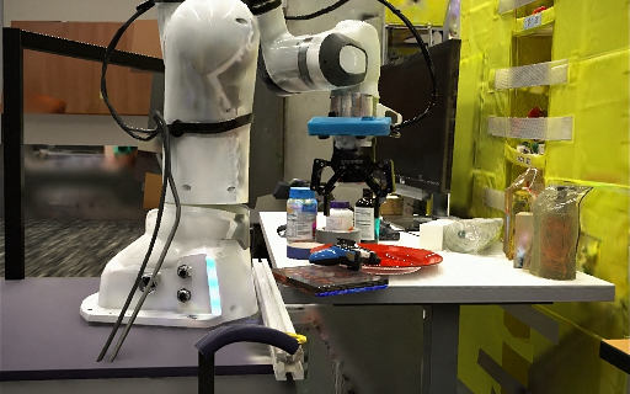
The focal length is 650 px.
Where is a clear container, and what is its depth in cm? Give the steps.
Pixel: (469, 241)
Edges: (473, 219), (473, 254)
Span in pixels = 254 - 219 = 35 px
Physical span ≈ 8.1 cm
Distance = focal length × physical span / span in pixels = 650 × 8.1 / 35 = 150.4 cm
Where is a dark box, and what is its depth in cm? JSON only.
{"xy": [341, 277], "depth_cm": 107.2}
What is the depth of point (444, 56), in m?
1.653
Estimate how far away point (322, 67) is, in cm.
103.1
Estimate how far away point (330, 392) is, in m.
1.927
